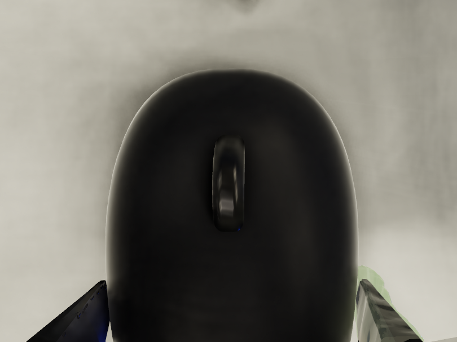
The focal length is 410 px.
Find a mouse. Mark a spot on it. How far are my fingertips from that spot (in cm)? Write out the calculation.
Where the fingertips would meet: at (234, 295), depth ~ 10.5 cm
Mouse: at (202, 234), depth ~ 8.1 cm
Ahead = object depth - fingertip depth = 8.1 - 10.5 = -2.4 cm
Right of the fingertips ~ -0.4 cm
Down from the fingertips ~ -2.0 cm
Total distance = sqrt(ahead**2 + right**2 + down**2) = sqrt((-2.4)**2 + (-0.4)**2 + (-2.0)**2) = 3.1 cm
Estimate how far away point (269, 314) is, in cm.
8.3
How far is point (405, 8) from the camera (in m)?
0.104
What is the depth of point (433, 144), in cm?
11.7
